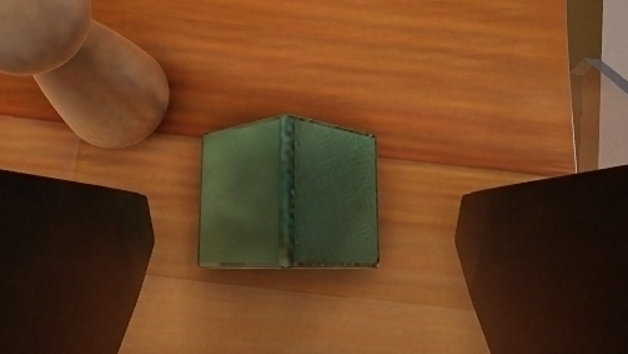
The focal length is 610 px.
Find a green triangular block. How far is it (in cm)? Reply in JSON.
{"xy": [262, 214], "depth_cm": 12.1}
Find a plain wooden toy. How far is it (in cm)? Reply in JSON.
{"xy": [44, 6], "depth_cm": 8.6}
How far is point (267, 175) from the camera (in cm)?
12.2
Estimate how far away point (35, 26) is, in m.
0.086
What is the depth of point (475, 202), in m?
0.103
